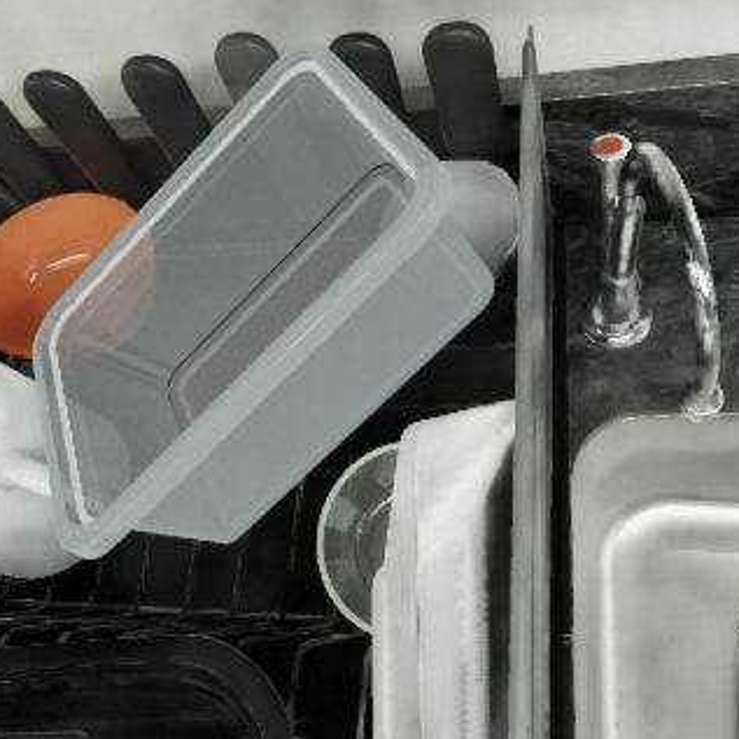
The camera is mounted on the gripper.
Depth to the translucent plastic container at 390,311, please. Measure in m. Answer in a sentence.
Measured from the camera, the translucent plastic container at 390,311 is 0.242 metres away.
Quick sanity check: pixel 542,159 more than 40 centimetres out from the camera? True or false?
False
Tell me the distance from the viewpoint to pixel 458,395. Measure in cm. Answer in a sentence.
Relative to the camera, pixel 458,395 sits at a depth of 38.2 centimetres.
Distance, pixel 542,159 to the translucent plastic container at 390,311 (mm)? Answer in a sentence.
From pixel 542,159 to the translucent plastic container at 390,311 it is 130 millimetres.
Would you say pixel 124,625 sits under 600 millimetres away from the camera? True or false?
True
